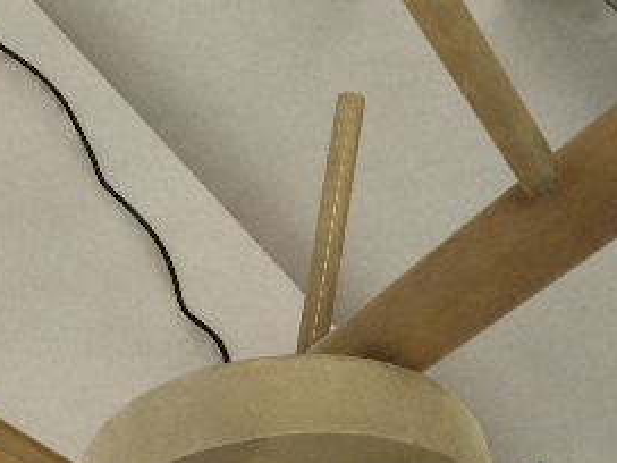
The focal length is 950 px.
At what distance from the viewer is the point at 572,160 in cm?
21.4

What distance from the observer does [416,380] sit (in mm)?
244

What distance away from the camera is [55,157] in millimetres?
599

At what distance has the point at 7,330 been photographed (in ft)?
1.601

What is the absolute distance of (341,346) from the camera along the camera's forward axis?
252 mm

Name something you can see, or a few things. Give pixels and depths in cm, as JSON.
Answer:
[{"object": "wooden holder", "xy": [590, 171], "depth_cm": 21.1}]

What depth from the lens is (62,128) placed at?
0.622 m

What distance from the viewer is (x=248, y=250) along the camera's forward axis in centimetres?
67.0

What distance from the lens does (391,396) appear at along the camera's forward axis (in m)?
0.234
